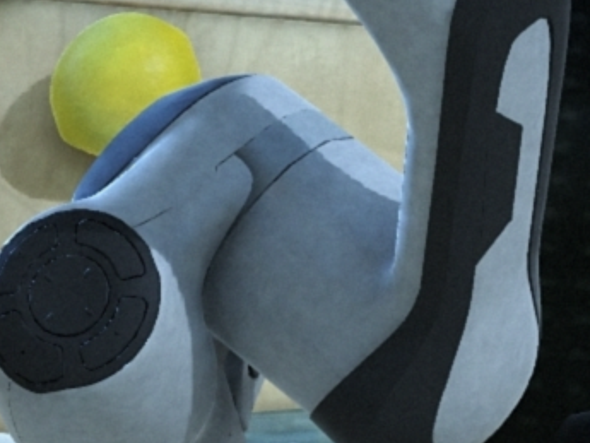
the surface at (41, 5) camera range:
1.81m
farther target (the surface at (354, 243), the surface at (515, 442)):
The surface at (515, 442)
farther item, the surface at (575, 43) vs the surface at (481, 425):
The surface at (575, 43)
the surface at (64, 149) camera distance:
1.78m
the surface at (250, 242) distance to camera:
1.39m
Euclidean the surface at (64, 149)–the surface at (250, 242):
0.40m
